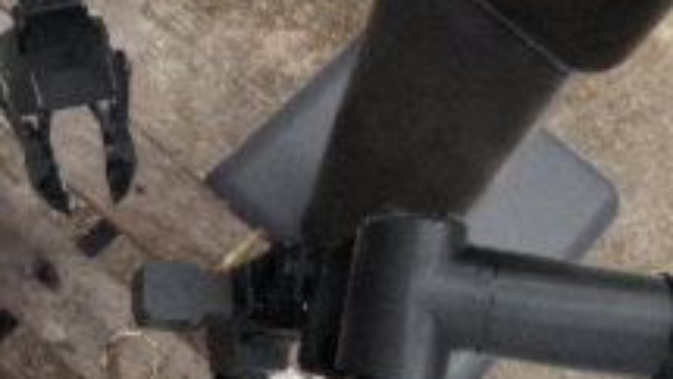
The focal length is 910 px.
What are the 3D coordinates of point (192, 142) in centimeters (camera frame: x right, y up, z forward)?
(-24.2, 7.8, 153.3)

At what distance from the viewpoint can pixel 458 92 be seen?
788 millimetres

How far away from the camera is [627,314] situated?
23.35 inches

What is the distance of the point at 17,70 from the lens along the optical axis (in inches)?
25.35

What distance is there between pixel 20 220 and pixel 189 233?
7.05 inches

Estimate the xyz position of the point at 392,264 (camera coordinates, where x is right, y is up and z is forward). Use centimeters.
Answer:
(3.6, -4.9, 59.2)

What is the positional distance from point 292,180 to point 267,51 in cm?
44.0

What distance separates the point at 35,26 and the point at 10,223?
423 millimetres

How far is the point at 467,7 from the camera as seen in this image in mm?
716

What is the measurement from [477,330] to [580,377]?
0.95m

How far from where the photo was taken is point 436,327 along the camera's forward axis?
1.944ft

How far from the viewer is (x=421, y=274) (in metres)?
0.59

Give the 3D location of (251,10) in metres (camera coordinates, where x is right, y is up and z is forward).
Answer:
(-0.152, 0.317, 1.656)

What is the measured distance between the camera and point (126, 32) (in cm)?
159.4

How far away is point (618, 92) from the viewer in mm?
1709

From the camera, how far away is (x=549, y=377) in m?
1.46
